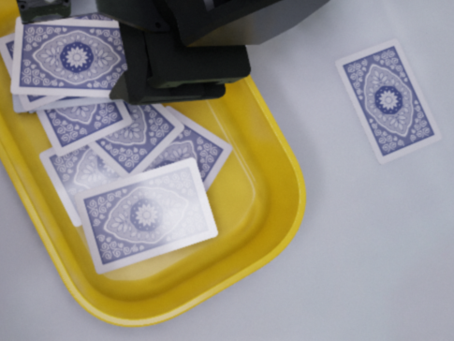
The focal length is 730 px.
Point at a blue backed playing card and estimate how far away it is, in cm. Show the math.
Position in the image: (386, 116)
Edges: (365, 48), (411, 152)
Size in the image = sqrt((411 - 365)**2 + (152 - 48)**2) = 114 px
Physical size ~ 8.7 cm
Depth = focal length * physical size / size in the image = 730 * 8.7 / 114 = 55.7 cm
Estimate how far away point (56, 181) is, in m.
0.50
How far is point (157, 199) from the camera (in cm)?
50.4
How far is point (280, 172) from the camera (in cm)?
49.6
